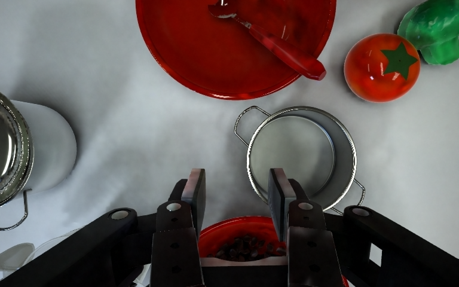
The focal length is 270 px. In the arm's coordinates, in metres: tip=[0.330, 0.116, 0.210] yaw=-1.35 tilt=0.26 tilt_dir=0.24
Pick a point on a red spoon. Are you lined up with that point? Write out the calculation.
Red spoon: at (262, 35)
Going straight down, the gripper lands at: (233, 162)
Error right in the picture ≈ 0.025 m
Error up in the picture ≈ 0.112 m
Picture right, in the arm's axes = (cos(yaw), sin(yaw)) = (cos(-1.35), sin(-1.35)) = (0.219, -0.976)
Picture up, in the arm's axes = (-sin(yaw), cos(yaw)) = (0.976, 0.219)
Move = error right × picture right + error up × picture up = 0.025 × (0.219, -0.976) + 0.112 × (0.976, 0.219) = (0.115, 0.000) m
Goal = tip + move = (0.330, 0.116) + (0.115, 0.000) = (0.445, 0.116) m
Length of the move = √(0.115² + 0.000²) = 0.115 m
Lined up (within 0.02 m)? 0.115 ≥ 0.02, so no
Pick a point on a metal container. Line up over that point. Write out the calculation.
Metal container: at (289, 134)
Going straight down, the gripper lands at: (233, 162)
Error right in the picture ≈ 0.057 m
Error up in the picture ≈ 0.028 m
Picture right, in the arm's axes = (cos(yaw), sin(yaw)) = (cos(-1.35), sin(-1.35)) = (0.219, -0.976)
Picture up, in the arm's axes = (-sin(yaw), cos(yaw)) = (0.976, 0.219)
Move = error right × picture right + error up × picture up = 0.057 × (0.219, -0.976) + 0.028 × (0.976, 0.219) = (0.040, -0.050) m
Goal = tip + move = (0.330, 0.116) + (0.040, -0.050) = (0.370, 0.066) m
Length of the move = √(0.040² + (-0.050)²) = 0.064 m
Already lined up (within 0.02 m)? 0.064 ≥ 0.02, so no
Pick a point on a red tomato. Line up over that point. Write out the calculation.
Red tomato: at (385, 54)
Going straight down, the gripper lands at: (233, 162)
Error right in the picture ≈ 0.128 m
Error up in the picture ≈ 0.094 m
Picture right, in the arm's axes = (cos(yaw), sin(yaw)) = (cos(-1.35), sin(-1.35)) = (0.219, -0.976)
Picture up, in the arm's axes = (-sin(yaw), cos(yaw)) = (0.976, 0.219)
Move = error right × picture right + error up × picture up = 0.128 × (0.219, -0.976) + 0.094 × (0.976, 0.219) = (0.120, -0.104) m
Goal = tip + move = (0.330, 0.116) + (0.120, -0.104) = (0.450, 0.012) m
Length of the move = √(0.120² + (-0.104)²) = 0.159 m
Already lined up (within 0.02 m)? 0.159 ≥ 0.02, so no
